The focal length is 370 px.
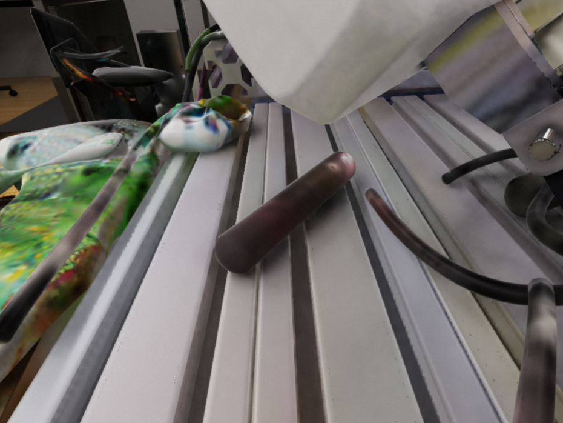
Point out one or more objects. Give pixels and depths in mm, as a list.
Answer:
- dark bar (269, 217): 138 mm

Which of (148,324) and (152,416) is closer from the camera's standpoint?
(152,416)

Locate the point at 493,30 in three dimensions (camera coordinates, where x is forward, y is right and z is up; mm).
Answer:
(85, 50, 43)

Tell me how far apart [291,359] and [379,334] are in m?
0.027

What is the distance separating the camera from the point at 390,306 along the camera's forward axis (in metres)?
0.128

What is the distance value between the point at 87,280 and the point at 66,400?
11.50 inches

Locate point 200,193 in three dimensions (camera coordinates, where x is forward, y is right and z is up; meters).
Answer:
(0.193, -0.039, 0.008)

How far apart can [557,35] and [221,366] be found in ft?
0.583

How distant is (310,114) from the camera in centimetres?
7.7

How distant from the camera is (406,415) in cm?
8.5

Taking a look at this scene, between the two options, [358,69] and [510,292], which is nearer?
[358,69]

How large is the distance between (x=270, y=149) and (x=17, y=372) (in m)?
0.269

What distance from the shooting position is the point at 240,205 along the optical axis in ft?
0.589

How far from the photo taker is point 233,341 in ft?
0.362

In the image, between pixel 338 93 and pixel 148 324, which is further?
pixel 148 324

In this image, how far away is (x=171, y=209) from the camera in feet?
0.657

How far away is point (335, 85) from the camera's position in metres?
0.067

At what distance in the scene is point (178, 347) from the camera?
0.110 m
